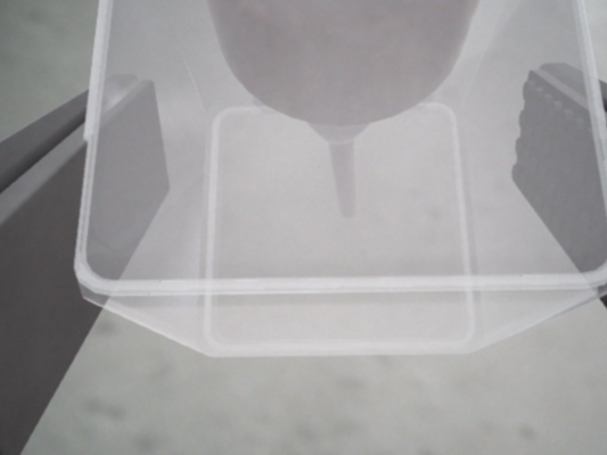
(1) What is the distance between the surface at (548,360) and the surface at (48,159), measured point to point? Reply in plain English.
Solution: Just about 0.150 metres.
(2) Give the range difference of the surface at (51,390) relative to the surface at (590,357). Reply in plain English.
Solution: Depth difference is -0.108 metres.
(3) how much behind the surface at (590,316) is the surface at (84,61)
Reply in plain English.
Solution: About 0.034 metres.
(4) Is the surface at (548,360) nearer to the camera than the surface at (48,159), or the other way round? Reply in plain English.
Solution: The surface at (48,159) is the nearer one.
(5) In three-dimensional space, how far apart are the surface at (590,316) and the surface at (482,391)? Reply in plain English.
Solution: Close to 0.039 metres.
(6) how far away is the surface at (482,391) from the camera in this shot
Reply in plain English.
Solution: Roughly 0.167 metres.
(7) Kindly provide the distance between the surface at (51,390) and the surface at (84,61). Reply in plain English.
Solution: Somewhere around 0.170 metres.
